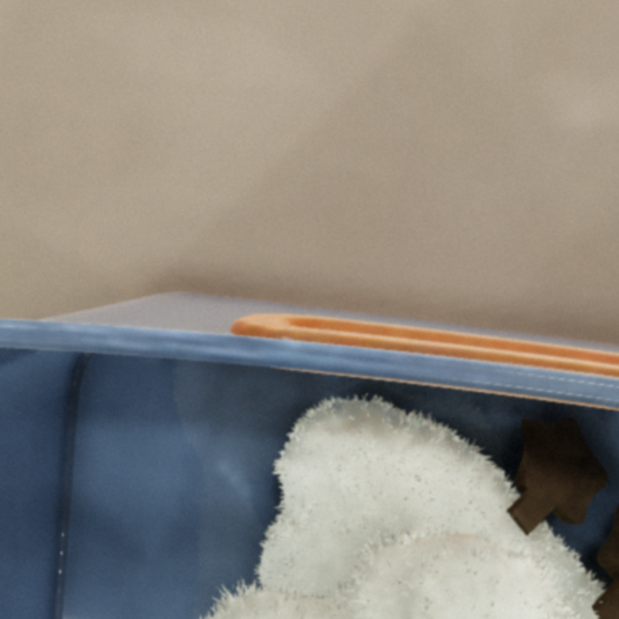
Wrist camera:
Operator: Measured from the camera, is the point at (568, 512) farther than the point at (434, 331)? Return a boolean.
Robot: true
Operator: i need the depth for the point at (434, 73)
Tell me briefly.
Robot: About 19.1cm from the camera.
Operator: Say the depth of the point at (283, 199). Answer in a sentence.
Robot: I'd estimate 20.0cm.
Operator: depth of the point at (280, 568)
Answer in a sentence.
Robot: It's 17.4cm away.
Operator: How far does the point at (407, 488) lie from the point of view of this shot? Answer in a sentence.
Robot: I'd estimate 16.6cm.
Operator: If I'm looking through this camera, how far away is the point at (542, 192)? Tell me briefly.
Robot: About 19.1cm from the camera.
